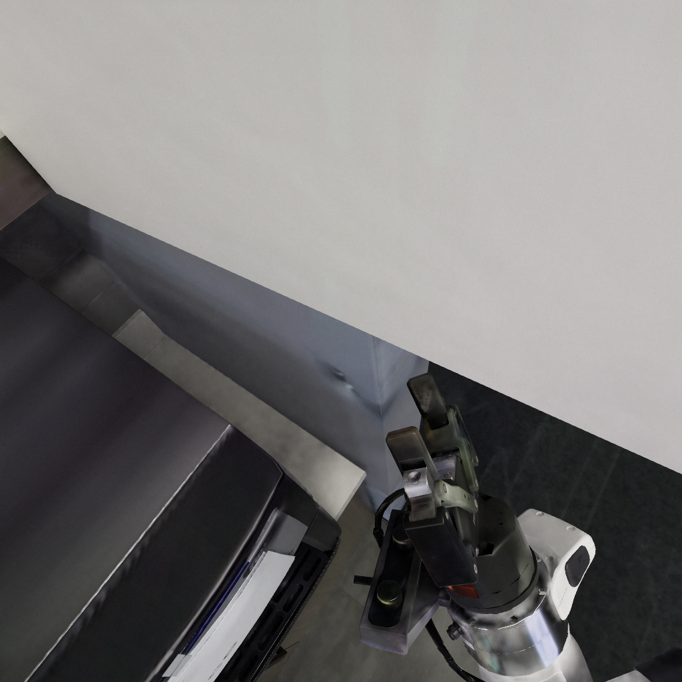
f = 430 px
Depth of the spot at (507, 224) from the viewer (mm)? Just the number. 153
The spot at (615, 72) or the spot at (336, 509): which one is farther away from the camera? spot at (336, 509)
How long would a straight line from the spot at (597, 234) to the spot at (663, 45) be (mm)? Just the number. 55
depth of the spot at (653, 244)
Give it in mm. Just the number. 130
